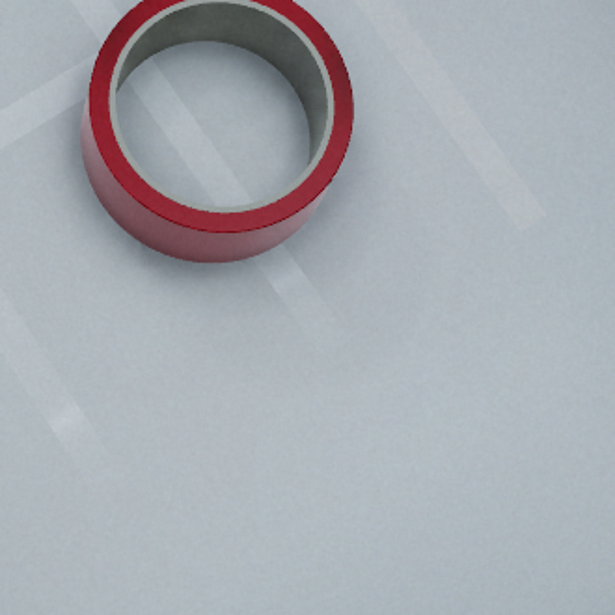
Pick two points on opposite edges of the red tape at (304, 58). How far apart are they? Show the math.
Actual span: about 9.4 cm
Edges: (95, 61), (331, 179)
Apparent span = sqrt((331 - 95)^2 + (179 - 61)^2) = 264 px
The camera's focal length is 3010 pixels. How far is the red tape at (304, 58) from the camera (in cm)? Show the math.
Depth = focal length * actual span / apparent span = 3010 * 9.4 / 264 = 107.2 cm
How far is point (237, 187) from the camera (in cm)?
111.5
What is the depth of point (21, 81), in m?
1.121
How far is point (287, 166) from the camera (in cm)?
111.9
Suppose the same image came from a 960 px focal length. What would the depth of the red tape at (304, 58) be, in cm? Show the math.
Depth = focal length * actual span / apparent span = 960 * 9.4 / 264 = 34.2 cm
